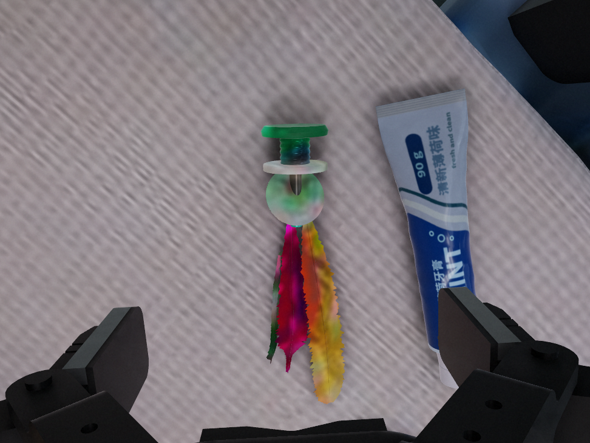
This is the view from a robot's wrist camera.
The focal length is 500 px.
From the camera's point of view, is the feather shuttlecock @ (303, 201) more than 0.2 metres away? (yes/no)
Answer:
yes
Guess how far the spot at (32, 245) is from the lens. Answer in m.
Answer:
about 0.340 metres
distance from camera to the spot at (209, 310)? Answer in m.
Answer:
about 0.353 metres
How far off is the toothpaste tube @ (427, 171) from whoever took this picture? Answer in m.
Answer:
about 0.308 metres
